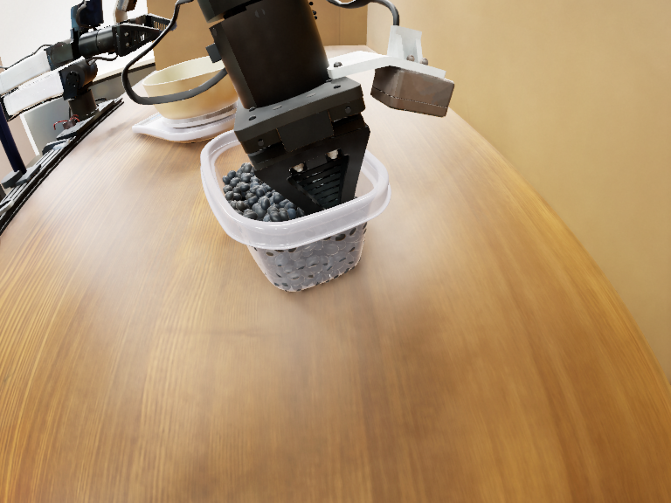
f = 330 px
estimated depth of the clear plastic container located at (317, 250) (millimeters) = 207
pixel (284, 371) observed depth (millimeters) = 192
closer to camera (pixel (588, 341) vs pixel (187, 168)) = pixel (588, 341)
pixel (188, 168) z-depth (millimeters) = 378
